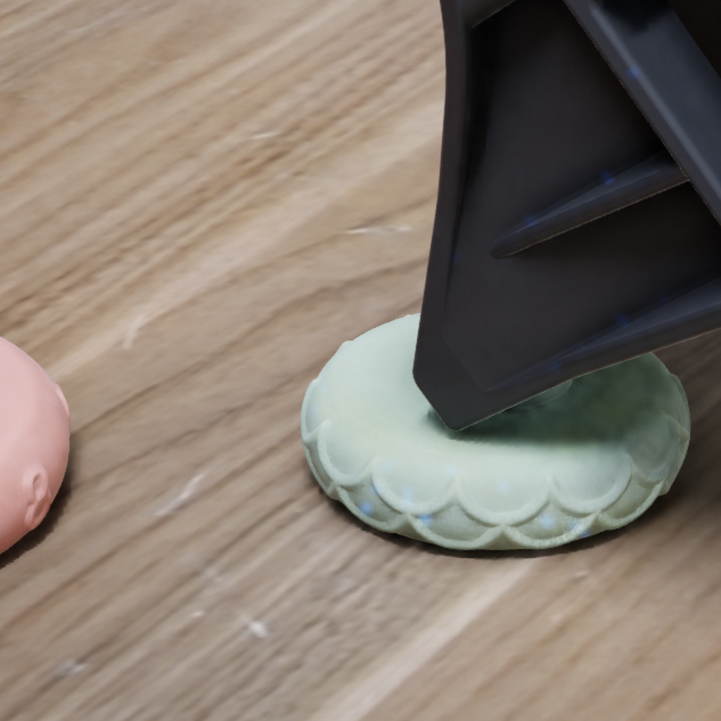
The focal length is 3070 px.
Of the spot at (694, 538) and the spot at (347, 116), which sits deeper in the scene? The spot at (347, 116)
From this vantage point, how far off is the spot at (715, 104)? 45.2 centimeters
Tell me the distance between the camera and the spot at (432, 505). 50.4 centimeters
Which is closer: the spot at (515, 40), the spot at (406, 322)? The spot at (515, 40)
